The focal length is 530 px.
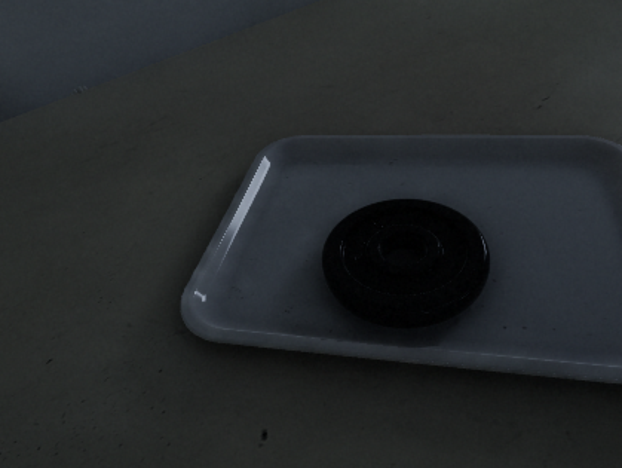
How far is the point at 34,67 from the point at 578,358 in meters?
0.556

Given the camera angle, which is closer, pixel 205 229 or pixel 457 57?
pixel 205 229

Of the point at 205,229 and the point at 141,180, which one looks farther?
the point at 141,180

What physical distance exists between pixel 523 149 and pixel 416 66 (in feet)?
0.608

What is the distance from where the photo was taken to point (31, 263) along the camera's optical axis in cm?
36.6

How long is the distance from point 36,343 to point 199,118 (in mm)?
257

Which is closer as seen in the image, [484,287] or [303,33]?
[484,287]

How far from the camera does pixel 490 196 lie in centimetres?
34.3

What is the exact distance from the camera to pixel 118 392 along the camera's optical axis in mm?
278

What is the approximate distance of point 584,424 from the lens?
0.231 m

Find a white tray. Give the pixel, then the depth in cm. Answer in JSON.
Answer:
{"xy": [582, 251], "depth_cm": 29.7}

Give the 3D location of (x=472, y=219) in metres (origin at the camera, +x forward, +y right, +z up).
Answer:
(0.330, 0.102, 0.010)

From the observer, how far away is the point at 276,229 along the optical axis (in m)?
0.349

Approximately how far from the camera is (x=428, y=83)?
48.2cm

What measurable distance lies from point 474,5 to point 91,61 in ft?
1.477

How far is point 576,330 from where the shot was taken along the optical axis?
10.23 inches

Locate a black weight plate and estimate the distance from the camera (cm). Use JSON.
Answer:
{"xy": [413, 220], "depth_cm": 31.8}

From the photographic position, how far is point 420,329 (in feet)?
0.898

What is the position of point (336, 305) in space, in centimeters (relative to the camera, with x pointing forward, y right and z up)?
(29.4, 1.4, -3.9)
